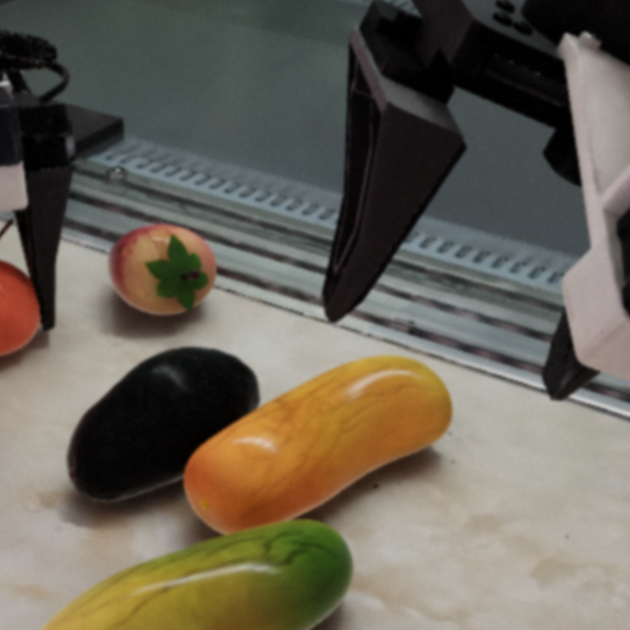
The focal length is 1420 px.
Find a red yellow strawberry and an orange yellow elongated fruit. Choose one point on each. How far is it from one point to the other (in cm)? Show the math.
Red yellow strawberry: at (144, 257), depth ≈ 68.6 cm
Orange yellow elongated fruit: at (361, 437), depth ≈ 57.9 cm
Difference across the image ≈ 13.2 cm
Depth difference = 68.6 - 57.9 = 10.7 cm
Straight-line distance = √(difference across the image² + depth difference²) = √(13.2² + 10.7²) = 17.0 cm
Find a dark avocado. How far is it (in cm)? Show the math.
Location: (214, 386)
Edges: (81, 494), (231, 354)
Size in pixels = √((231 - 81)² + (494 - 354)²) = 205 px
Physical size ≈ 8.8 cm
Distance = focal length × physical size / size in pixels = 1420 × 8.8 / 205 = 61.0 cm
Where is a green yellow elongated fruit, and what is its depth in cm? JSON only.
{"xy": [177, 596], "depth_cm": 47.5}
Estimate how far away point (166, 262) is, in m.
0.684
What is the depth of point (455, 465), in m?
0.610
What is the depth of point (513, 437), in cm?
62.9
